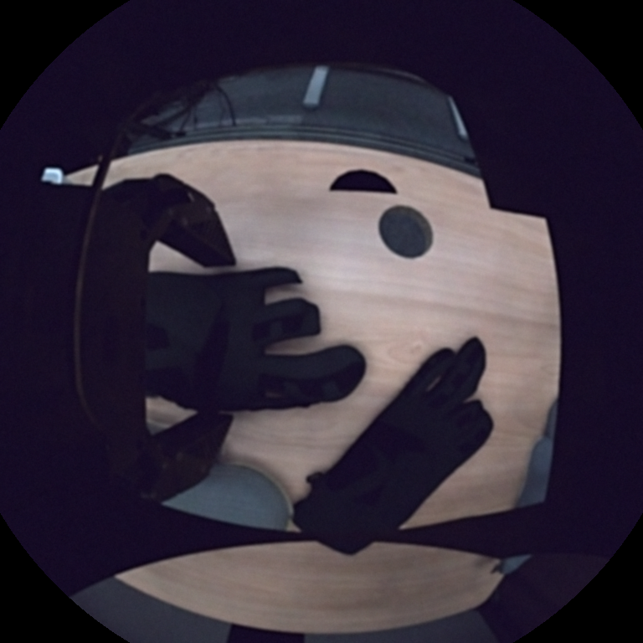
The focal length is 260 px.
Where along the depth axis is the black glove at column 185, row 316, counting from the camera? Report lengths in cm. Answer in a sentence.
In camera coordinates, the black glove at column 185, row 316 has a depth of 17.2cm.

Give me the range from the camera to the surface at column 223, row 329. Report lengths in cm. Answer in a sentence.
The distance between the camera and the surface at column 223, row 329 comes out to 17.3cm.

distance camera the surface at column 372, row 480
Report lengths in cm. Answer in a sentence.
The scene depth at the surface at column 372, row 480 is 16.9cm.

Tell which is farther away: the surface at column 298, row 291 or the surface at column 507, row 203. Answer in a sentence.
As for the surface at column 298, row 291 and the surface at column 507, row 203, the farther away is the surface at column 298, row 291.

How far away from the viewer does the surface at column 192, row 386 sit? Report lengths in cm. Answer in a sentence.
From the lens, the surface at column 192, row 386 is about 16.2cm away.

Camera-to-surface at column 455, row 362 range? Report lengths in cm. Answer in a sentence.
From the lens, the surface at column 455, row 362 is about 18.0cm away.

